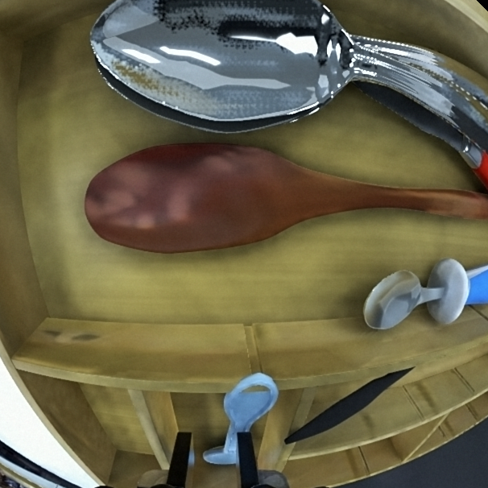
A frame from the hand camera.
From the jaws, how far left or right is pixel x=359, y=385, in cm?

right 9

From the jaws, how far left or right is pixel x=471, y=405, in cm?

right 29

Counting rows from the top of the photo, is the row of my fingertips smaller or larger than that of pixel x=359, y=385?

larger

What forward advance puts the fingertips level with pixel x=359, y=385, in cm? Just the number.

3

